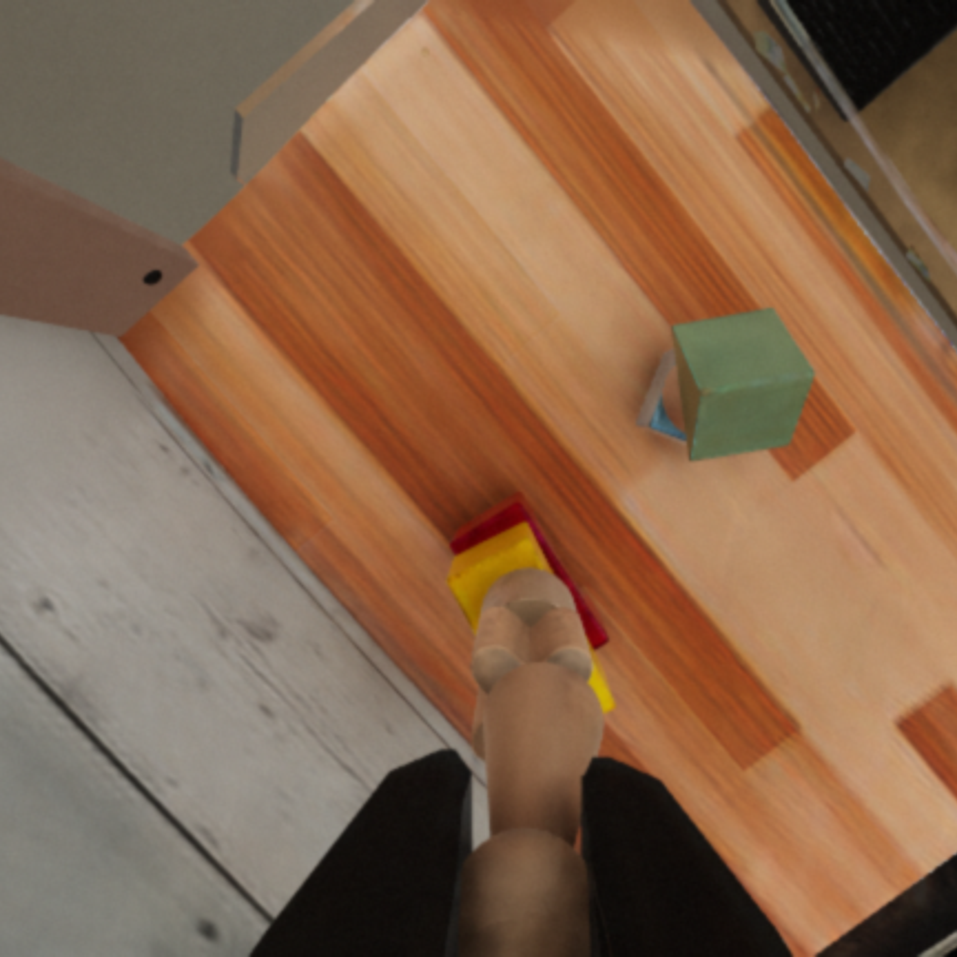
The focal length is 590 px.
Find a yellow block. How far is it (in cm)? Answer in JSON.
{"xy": [479, 570], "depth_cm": 17.7}
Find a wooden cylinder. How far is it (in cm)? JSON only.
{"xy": [526, 594], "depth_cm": 15.0}
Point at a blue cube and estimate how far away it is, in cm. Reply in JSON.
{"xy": [650, 417], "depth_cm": 20.5}
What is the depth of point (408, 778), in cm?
8.0
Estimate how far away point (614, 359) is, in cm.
22.8
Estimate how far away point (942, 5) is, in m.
0.416
